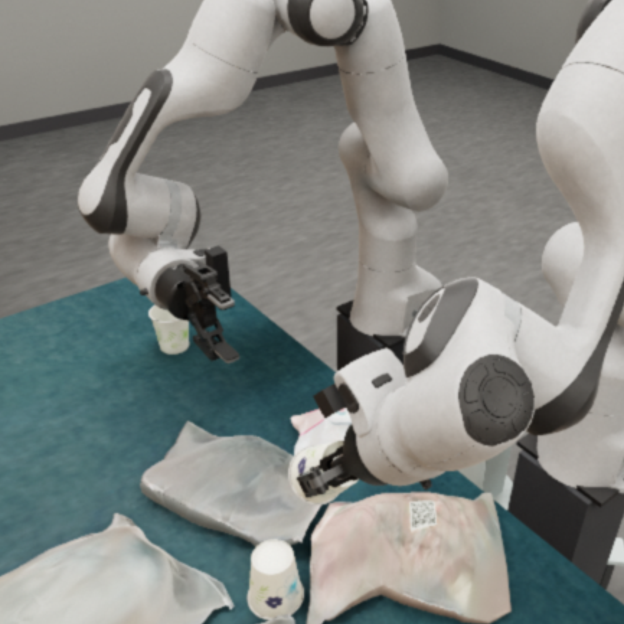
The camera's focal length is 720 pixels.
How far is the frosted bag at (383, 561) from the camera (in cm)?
99.1
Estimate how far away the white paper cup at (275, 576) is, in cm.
88.6
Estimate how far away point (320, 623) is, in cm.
90.5
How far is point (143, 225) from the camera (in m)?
1.090
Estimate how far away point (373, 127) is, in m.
1.180
